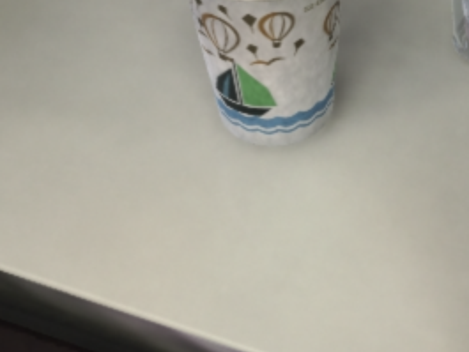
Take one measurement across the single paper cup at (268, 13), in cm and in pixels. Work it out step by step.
True span ≈ 7.5 cm
Edges: (189, 4), (339, 22)
Span in pixels = √((339 − 189)² + (22 − 4)²) = 151 px
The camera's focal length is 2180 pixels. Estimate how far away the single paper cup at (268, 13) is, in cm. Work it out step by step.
Distance = focal length × true span ÷ span in pixels = 2180 × 7.5 ÷ 151 = 108.3 cm
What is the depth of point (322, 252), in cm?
106.7
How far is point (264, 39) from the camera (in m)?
1.06
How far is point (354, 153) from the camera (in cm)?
111.5
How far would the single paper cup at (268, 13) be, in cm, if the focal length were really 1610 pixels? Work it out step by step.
Distance = focal length × true span ÷ span in pixels = 1610 × 7.5 ÷ 151 = 80.0 cm
